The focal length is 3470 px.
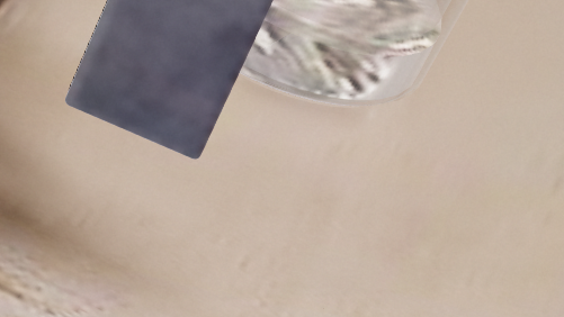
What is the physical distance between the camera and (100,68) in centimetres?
55.4

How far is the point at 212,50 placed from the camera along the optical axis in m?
0.549

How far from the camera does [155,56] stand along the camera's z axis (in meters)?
0.552

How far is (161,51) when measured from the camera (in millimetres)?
551

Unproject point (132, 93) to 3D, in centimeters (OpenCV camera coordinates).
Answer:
(-2.4, -1.0, 55.6)

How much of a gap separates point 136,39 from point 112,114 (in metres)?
0.015

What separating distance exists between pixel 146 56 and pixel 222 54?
12mm

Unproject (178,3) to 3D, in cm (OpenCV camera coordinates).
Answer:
(-1.6, -2.4, 54.6)

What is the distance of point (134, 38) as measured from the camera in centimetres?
55.1

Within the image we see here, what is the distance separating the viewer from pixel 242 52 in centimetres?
54.9

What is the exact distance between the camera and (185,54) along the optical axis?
551mm

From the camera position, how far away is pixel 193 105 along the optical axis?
0.555m

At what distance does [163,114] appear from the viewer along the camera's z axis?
1.827ft

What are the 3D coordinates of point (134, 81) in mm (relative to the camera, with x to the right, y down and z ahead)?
(-24, -12, 555)
